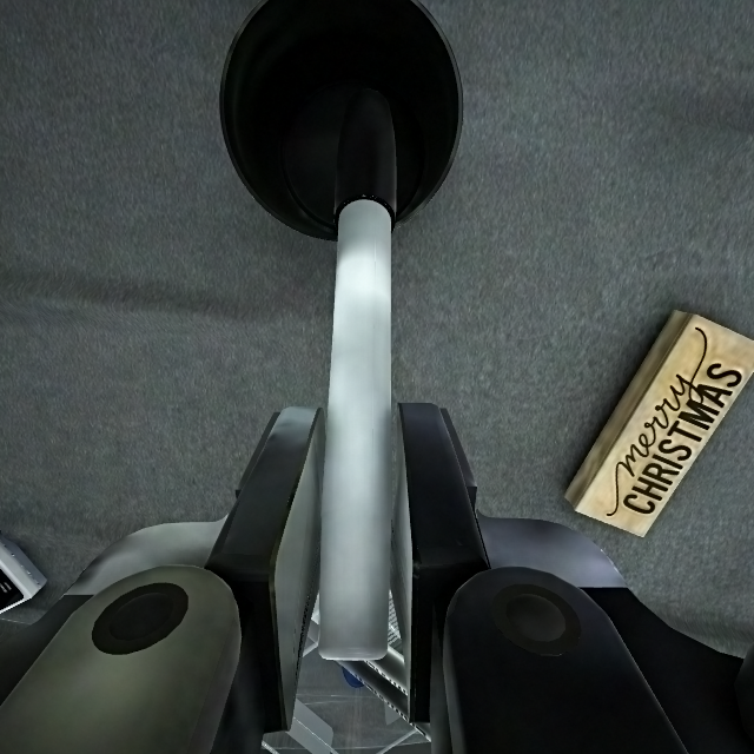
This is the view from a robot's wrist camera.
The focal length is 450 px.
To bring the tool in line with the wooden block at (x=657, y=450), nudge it right.
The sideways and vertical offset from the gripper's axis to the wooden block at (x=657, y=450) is 17.3 cm to the right and 9.4 cm down.
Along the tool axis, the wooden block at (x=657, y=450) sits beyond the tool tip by 17.4 cm.
